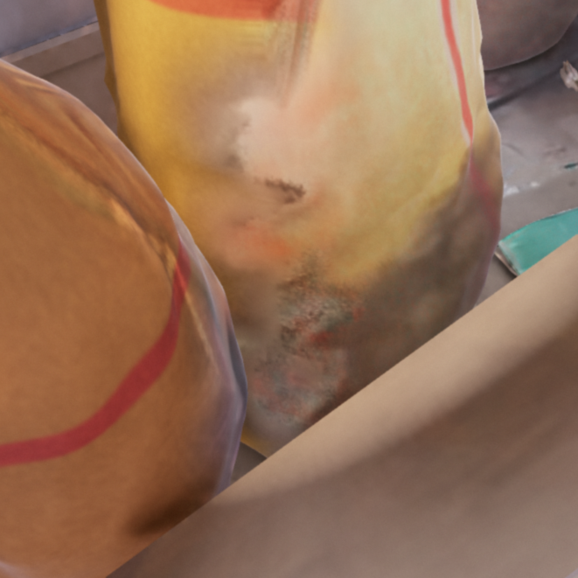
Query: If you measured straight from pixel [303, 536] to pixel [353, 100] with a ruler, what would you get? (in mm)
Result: 355 millimeters
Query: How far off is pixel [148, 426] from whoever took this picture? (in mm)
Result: 547 millimeters
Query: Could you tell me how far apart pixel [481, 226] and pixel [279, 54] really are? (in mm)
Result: 294 millimeters
